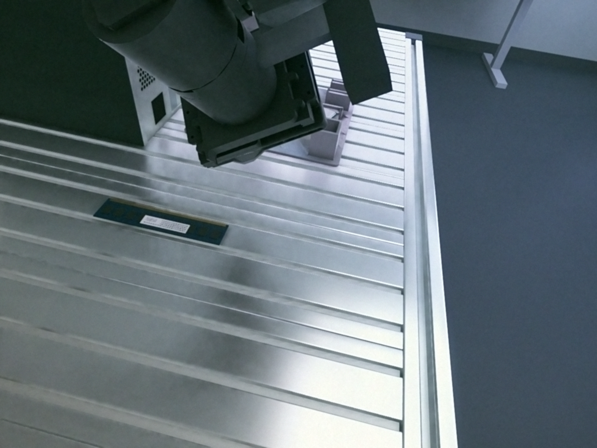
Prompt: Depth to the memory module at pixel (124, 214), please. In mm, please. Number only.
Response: 380

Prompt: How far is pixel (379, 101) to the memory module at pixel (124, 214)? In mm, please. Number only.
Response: 448

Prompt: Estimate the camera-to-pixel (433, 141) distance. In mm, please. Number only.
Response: 2034

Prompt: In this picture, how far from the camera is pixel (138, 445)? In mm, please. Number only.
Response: 242

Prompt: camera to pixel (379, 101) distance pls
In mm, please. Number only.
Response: 630

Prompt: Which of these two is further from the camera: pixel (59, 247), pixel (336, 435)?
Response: pixel (59, 247)

